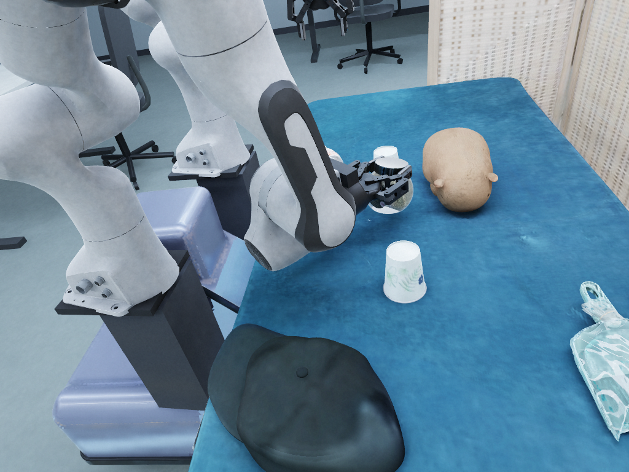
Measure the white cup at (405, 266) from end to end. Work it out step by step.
Real size ≈ 10.2 cm
Opposite edges: (405, 240), (405, 303)
Size in the image = 303 - 240 = 63 px
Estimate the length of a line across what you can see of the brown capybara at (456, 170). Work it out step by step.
Real size ≈ 13.0 cm
Opposite edges: (427, 180), (490, 159)
Size in the image = sqrt((490 - 427)^2 + (180 - 159)^2) = 66 px
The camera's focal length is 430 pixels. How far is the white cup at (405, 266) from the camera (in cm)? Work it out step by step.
Depth = focal length * real size / size in the image = 430 * 10.2 / 63 = 69.6 cm
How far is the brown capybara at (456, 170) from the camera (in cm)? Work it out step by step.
Depth = focal length * real size / size in the image = 430 * 13.0 / 66 = 84.7 cm
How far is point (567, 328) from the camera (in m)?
0.621
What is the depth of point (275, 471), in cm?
50.9
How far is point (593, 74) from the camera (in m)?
1.327
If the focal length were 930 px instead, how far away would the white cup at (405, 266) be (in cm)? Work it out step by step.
Depth = focal length * real size / size in the image = 930 * 10.2 / 63 = 150.6 cm
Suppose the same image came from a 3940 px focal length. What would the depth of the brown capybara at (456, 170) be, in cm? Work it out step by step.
Depth = focal length * real size / size in the image = 3940 * 13.0 / 66 = 776.1 cm
